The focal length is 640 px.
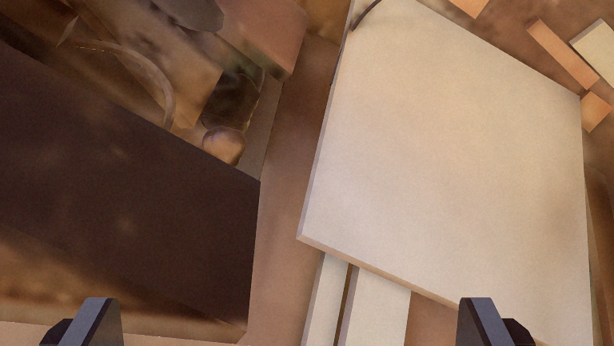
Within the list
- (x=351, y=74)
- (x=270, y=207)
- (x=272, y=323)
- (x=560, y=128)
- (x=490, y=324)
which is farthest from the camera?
(x=560, y=128)

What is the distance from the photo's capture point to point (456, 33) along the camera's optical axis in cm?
98.4

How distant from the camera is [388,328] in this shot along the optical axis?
721 millimetres

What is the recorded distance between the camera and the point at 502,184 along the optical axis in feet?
2.908

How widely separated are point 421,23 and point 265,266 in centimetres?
45.4

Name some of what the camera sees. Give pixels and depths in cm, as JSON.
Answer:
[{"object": "orange-brown wooden strip", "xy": [541, 36], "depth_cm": 99.6}, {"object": "small wood offcut", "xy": [591, 113], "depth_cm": 107.9}]

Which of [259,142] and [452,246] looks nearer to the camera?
[452,246]

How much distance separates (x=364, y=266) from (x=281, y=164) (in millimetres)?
177

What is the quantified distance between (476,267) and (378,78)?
27.6 centimetres

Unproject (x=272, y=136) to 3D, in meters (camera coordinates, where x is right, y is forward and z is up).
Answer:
(-0.045, 0.838, 0.047)

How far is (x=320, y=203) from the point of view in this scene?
0.729m

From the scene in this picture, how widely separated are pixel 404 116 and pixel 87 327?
0.740 m

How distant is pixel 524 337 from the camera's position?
148mm

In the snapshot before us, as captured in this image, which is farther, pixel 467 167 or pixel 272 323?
pixel 467 167

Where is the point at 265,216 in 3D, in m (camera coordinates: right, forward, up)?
(-0.049, 0.764, -0.052)

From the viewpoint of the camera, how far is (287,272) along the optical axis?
739 millimetres

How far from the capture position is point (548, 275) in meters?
0.852

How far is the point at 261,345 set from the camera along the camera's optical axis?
0.673 meters
